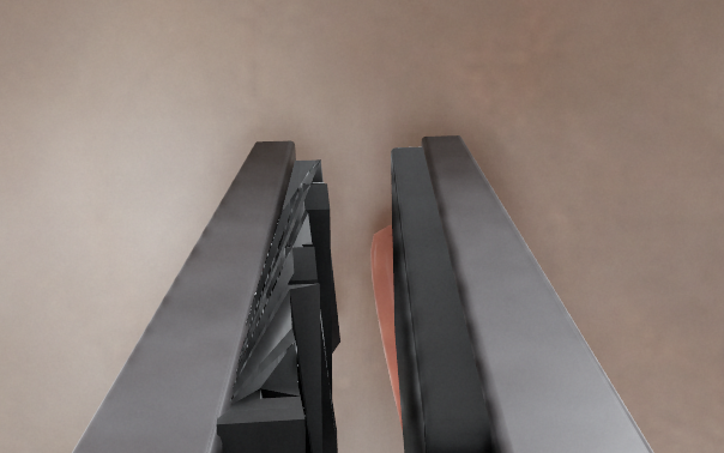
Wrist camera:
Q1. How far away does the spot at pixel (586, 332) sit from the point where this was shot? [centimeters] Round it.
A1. Approx. 9 centimeters.

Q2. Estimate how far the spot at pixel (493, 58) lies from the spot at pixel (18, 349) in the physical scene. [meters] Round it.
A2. Approx. 0.06 meters.

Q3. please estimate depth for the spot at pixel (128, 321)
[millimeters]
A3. Approx. 92 millimeters.

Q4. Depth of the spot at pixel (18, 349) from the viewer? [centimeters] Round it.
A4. Approx. 9 centimeters.

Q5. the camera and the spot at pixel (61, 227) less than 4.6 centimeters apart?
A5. No.

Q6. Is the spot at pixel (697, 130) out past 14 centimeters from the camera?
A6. No.

